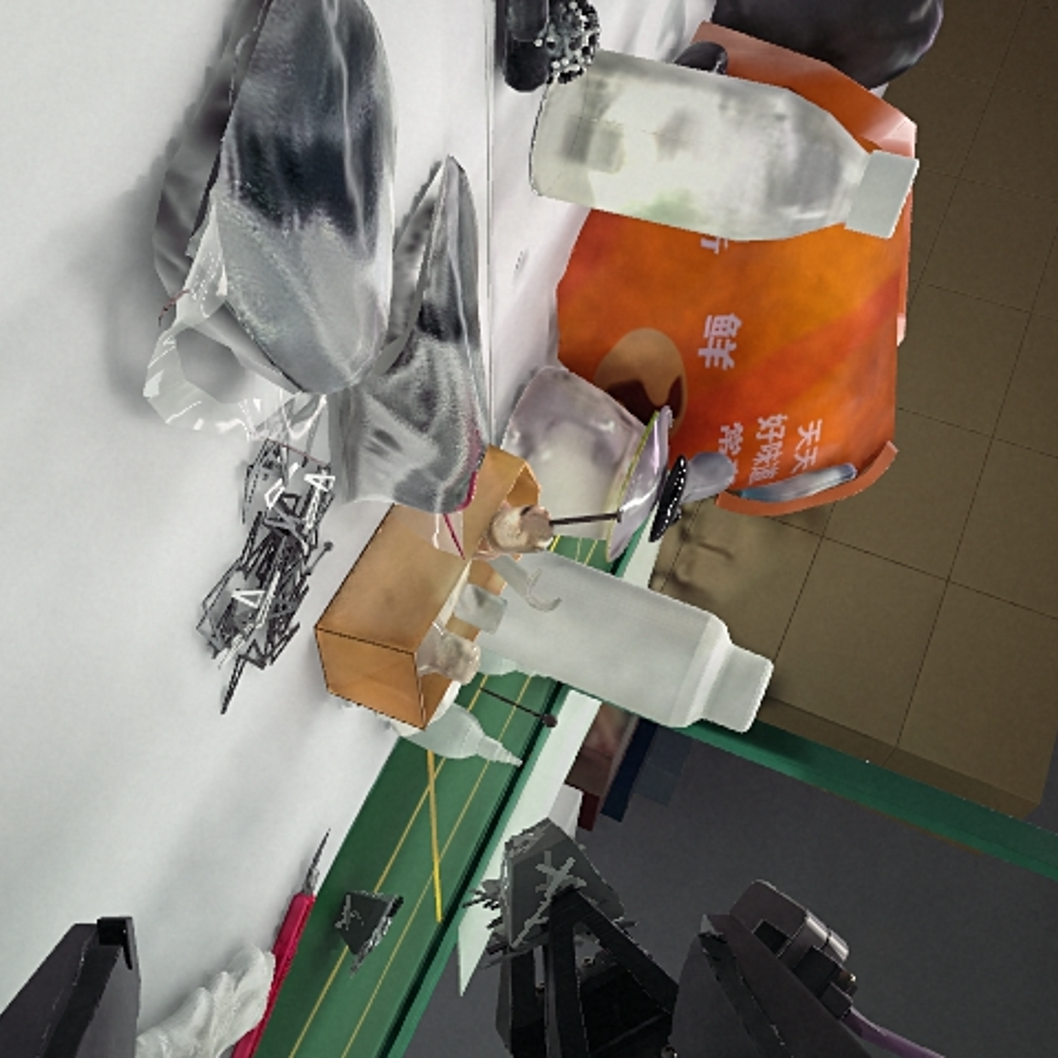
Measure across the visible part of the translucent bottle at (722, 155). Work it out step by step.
Actual span ≈ 14.1 cm
Opposite edges: (538, 115), (859, 186)
Apparent span = √((859 − 538)² + (186 − 115)²) = 329 px
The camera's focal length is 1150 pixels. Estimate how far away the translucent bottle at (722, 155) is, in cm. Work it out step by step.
Depth = focal length × actual span / apparent span = 1150 × 14.1 / 329 = 49.3 cm
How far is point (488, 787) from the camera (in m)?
1.238
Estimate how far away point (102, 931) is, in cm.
10.0
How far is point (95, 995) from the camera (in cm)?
9.0
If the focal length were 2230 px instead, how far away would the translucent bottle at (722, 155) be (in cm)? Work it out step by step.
Depth = focal length × actual span / apparent span = 2230 × 14.1 / 329 = 95.6 cm
